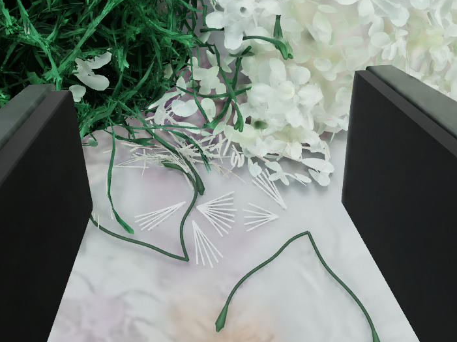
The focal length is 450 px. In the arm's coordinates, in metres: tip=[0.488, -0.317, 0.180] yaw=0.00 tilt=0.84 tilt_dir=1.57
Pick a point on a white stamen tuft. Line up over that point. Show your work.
White stamen tuft: at (196, 227)
Spot straight below the gripper: (212, 267)
Gap right in the picture ≈ -0.007 m
Gap up in the picture ≈ 0.021 m
Picture right, in the arm's axes = (cos(yaw), sin(yaw)) = (cos(0.00), sin(0.00)) = (1.000, 0.000)
Picture up, in the arm's axes = (-sin(yaw), cos(yaw)) = (0.000, 1.000)
Move = gap right * picture right + gap up * picture up = -0.007 * (1.000, 0.000) + 0.021 * (0.000, 1.000) = (-0.007, 0.021) m
Goal = tip + move = (0.488, -0.317) + (-0.007, 0.021) = (0.481, -0.296) m
Length of the move = sqrt((-0.007)^2 + 0.021^2) = 0.022 m
Lined up before moving (within 0.02 m)? 0.022 >= 0.02, so no
